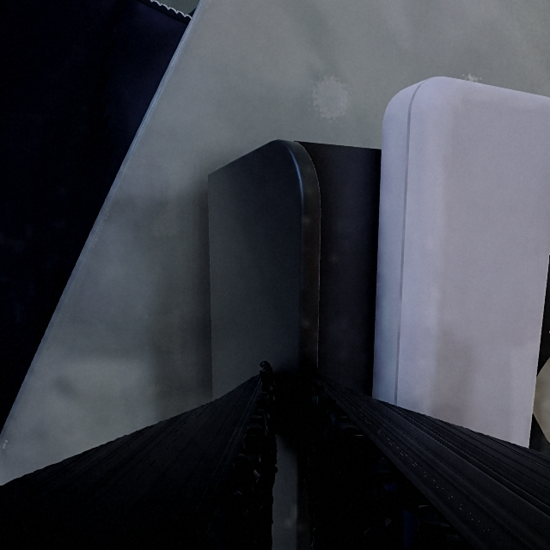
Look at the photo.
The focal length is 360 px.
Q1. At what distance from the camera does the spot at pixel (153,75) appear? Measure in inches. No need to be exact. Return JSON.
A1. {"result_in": 15}

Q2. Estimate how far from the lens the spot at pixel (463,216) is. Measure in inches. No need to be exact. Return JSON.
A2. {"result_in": 3}

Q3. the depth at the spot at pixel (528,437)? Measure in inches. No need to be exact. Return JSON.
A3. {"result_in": 4}

